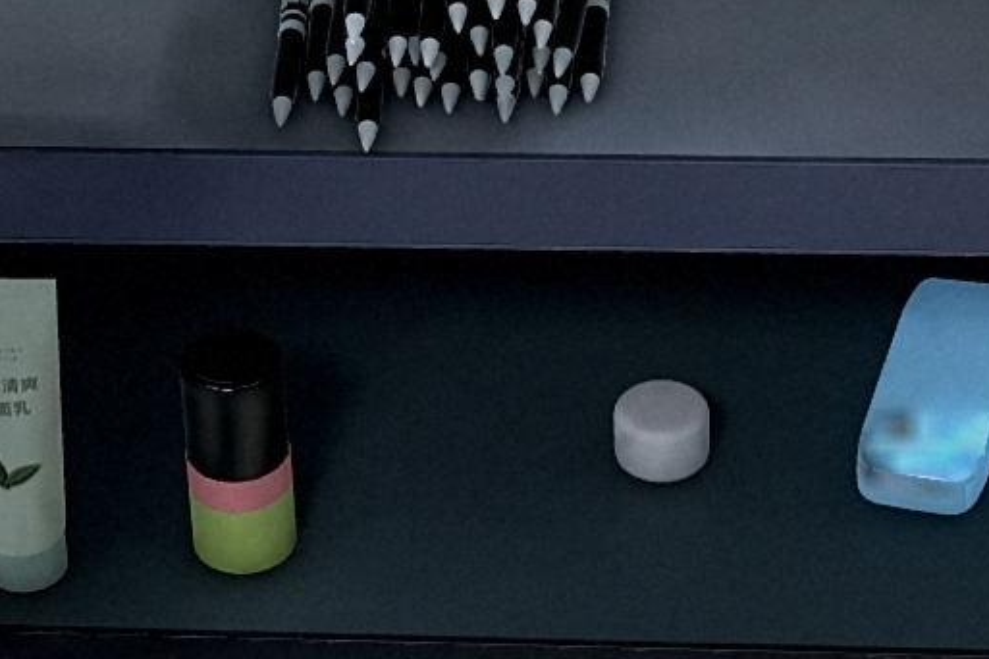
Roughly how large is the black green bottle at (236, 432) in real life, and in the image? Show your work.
Actual span ≈ 11.7 cm
Endpoints: (228, 327), (247, 574)
Span in the image = √((247 - 228)² + (574 - 327)²) = 248 px
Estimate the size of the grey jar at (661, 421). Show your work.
Actual span ≈ 4.8 cm
Endpoints: (661, 380), (661, 481)
Span in the image = 481 - 380 = 101 px
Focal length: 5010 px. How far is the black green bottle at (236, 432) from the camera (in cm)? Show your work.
Distance from the camera = focal length · actual span / span in the image = 5010 · 11.7 / 248 = 236.4 cm
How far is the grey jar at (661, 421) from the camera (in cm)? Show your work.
Distance from the camera = focal length · actual span / span in the image = 5010 · 4.8 / 101 = 238.1 cm
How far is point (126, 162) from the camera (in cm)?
207.1
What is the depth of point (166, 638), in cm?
223.2
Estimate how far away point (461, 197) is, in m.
2.06
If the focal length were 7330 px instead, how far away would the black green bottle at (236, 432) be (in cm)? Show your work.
Distance from the camera = focal length · actual span / span in the image = 7330 · 11.7 / 248 = 345.8 cm
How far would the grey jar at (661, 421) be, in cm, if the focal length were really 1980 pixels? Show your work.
Distance from the camera = focal length · actual span / span in the image = 1980 · 4.8 / 101 = 94.1 cm
